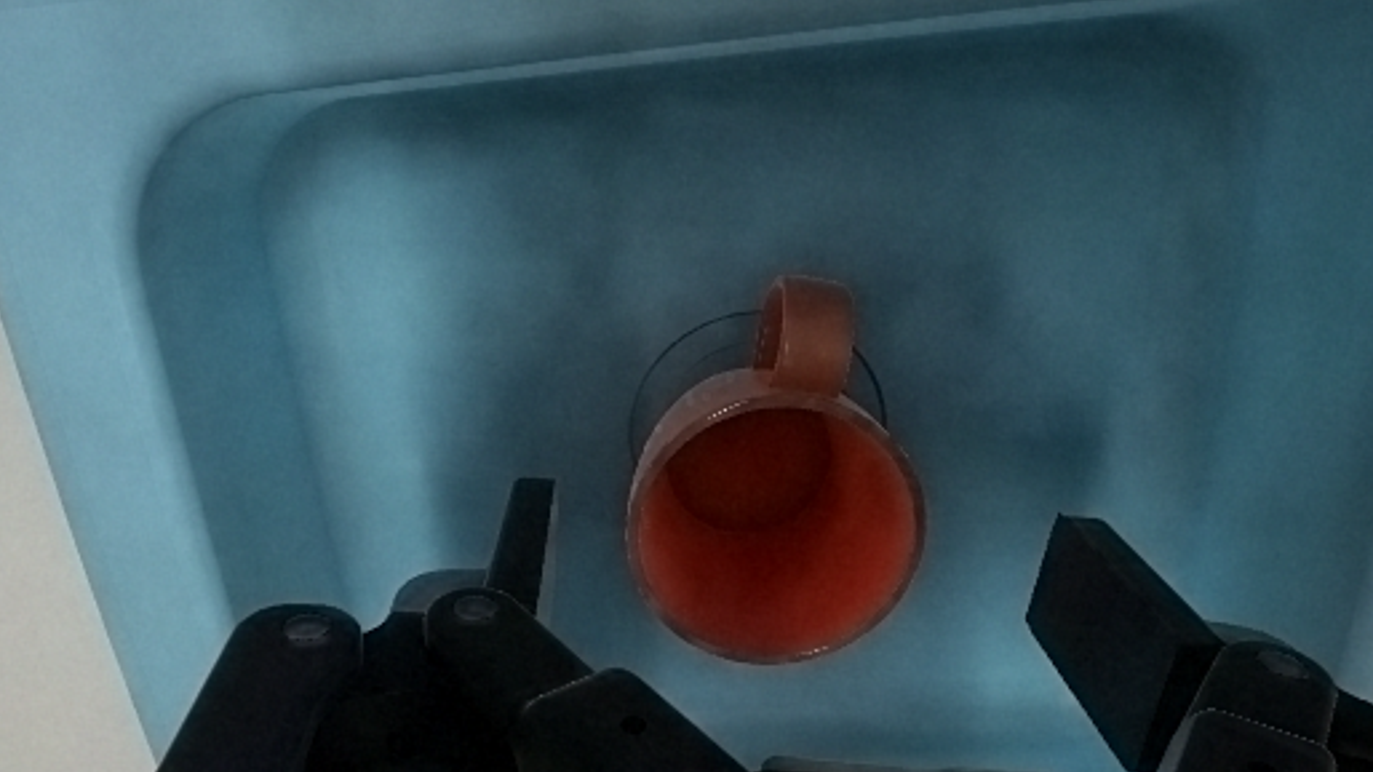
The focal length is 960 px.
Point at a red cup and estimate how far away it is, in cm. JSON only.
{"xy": [781, 495], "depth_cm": 22.6}
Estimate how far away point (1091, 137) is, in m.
0.190
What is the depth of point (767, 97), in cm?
18.9
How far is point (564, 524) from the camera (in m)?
0.232
